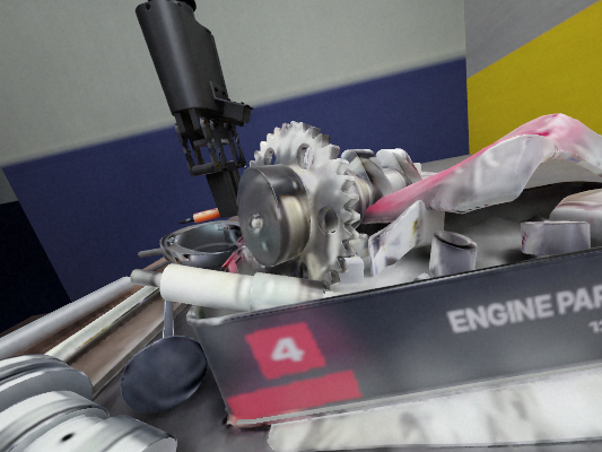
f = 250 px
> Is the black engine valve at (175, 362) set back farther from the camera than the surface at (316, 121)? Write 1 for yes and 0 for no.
0
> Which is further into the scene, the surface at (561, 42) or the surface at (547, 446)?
The surface at (561, 42)
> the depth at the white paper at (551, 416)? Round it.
6 centimetres
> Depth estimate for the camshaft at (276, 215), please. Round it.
8 centimetres
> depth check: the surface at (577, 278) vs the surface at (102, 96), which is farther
The surface at (102, 96)
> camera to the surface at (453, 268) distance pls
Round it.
8 centimetres
